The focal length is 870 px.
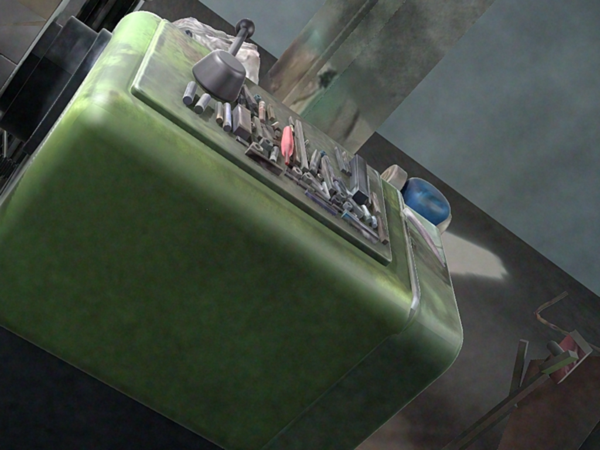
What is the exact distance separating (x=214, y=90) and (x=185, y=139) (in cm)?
14.5

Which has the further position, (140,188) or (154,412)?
(154,412)

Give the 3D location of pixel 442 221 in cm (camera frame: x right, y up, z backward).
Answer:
(41.3, 1.1, -253.9)

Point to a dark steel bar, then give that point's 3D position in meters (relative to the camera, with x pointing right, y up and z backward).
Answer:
(360, 169), at (0.097, 0.089, -1.407)

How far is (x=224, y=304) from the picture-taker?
125.2 centimetres

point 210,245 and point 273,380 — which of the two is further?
point 273,380

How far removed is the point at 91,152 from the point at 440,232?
1585 millimetres

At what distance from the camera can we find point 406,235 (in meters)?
1.42

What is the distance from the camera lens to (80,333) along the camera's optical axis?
1285 millimetres

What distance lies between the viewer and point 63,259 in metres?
1.22

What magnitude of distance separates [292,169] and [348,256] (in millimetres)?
153

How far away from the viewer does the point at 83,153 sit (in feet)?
3.69

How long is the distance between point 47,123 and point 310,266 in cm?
43.0

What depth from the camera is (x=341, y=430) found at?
1378 mm

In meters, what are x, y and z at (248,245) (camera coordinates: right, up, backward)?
(-0.070, -0.028, -1.196)

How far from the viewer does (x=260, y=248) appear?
1198mm

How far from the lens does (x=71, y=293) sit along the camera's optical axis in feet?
4.09

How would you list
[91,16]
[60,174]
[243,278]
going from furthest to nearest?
[91,16] → [243,278] → [60,174]

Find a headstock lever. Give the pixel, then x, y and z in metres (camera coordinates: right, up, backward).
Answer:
(212, 68), at (-0.128, 0.227, -1.271)
